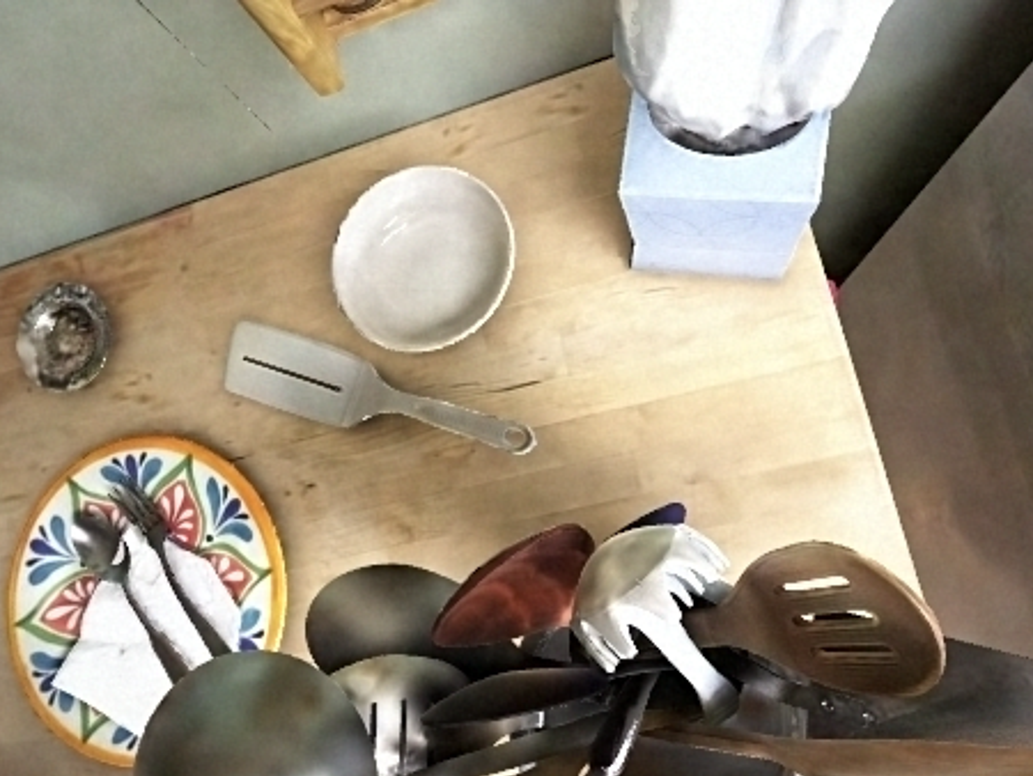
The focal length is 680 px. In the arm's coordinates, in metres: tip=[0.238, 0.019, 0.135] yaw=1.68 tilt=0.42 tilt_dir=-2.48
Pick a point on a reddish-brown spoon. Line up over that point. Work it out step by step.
Reddish-brown spoon: at (522, 588)
Where the gripper would land: (583, 645)
Gap right in the image: about -0.026 m
Gap up in the image: about 0.015 m
Image right, in the arm's axes = (cos(yaw), sin(yaw)) = (cos(1.68), sin(1.68)) = (-0.109, 0.994)
Image up, in the arm's axes = (-sin(yaw), cos(yaw)) = (-0.994, -0.109)
Move = gap right * image right + gap up * image up = -0.026 * (-0.109, 0.994) + 0.015 * (-0.994, -0.109) = (-0.012, -0.027) m
Target = tip + move = (0.238, 0.019) + (-0.012, -0.027) = (0.226, -0.008) m
Distance to move = sqrt((-0.012)^2 + (-0.027)^2) = 0.030 m
Lined up before moving (within 0.02 m)? 0.030 >= 0.02, so no
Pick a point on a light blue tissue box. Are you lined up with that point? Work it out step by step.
Light blue tissue box: at (733, 214)
Where the gripper would land: (583, 645)
Gap right in the image: about 0.074 m
Gap up in the image: about 0.213 m
Image right, in the arm's axes = (cos(yaw), sin(yaw)) = (cos(1.68), sin(1.68)) = (-0.109, 0.994)
Image up, in the arm's axes = (-sin(yaw), cos(yaw)) = (-0.994, -0.109)
Move = gap right * image right + gap up * image up = 0.074 * (-0.109, 0.994) + 0.213 * (-0.994, -0.109) = (-0.220, 0.050) m
Target = tip + move = (0.238, 0.019) + (-0.220, 0.050) = (0.018, 0.069) m
Distance to move = sqrt((-0.220)^2 + 0.050^2) = 0.226 m
Lined up (within 0.02 m)? 0.226 >= 0.02, so no
